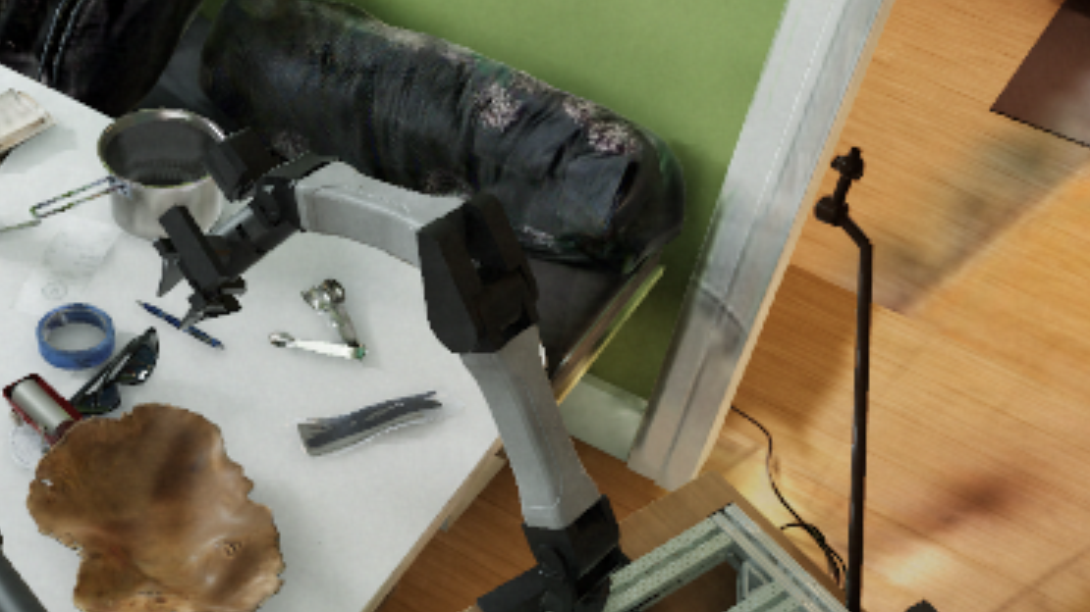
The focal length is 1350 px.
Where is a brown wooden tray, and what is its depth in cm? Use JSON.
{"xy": [142, 563], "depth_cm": 144.5}
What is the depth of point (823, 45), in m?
1.88
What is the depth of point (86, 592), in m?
1.38
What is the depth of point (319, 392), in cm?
165.4
